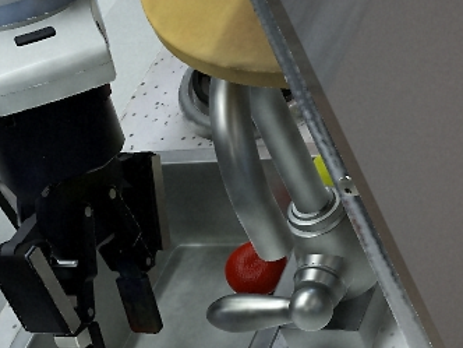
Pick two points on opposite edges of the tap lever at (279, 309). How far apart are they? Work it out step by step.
True size ≈ 7.3 cm
Edge pixels: (220, 329), (343, 289)
Size in pixels = √((343 − 220)² + (329 − 289)²) = 129 px
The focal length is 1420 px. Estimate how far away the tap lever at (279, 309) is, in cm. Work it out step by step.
Depth = focal length × true size ÷ size in pixels = 1420 × 7.3 ÷ 129 = 80.4 cm
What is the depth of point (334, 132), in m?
0.496
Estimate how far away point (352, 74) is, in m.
0.500
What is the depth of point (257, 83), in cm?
56.2
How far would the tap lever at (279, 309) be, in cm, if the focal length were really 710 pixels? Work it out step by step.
Depth = focal length × true size ÷ size in pixels = 710 × 7.3 ÷ 129 = 40.2 cm
